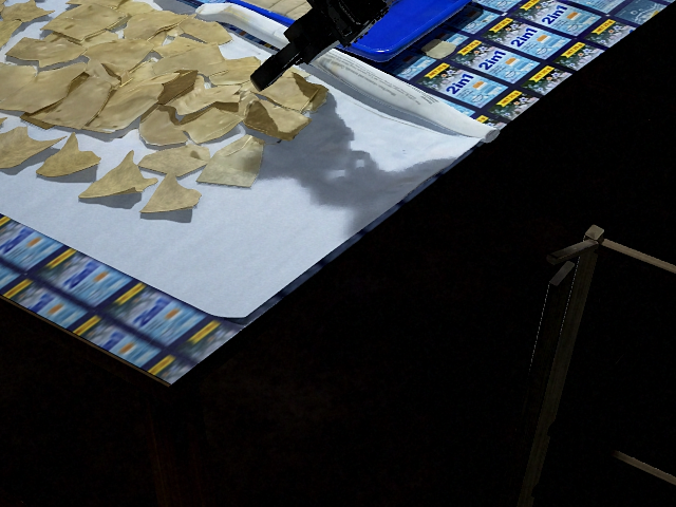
Q: Find the distance between pixel (x=670, y=381) and the camera.
A: about 294 centimetres
Q: Along the viewing direction, how far away is pixel (x=600, y=446)?
A: about 268 centimetres
Q: Report the depth value at the thin flat sheet at (x=90, y=92).
A: about 262 centimetres
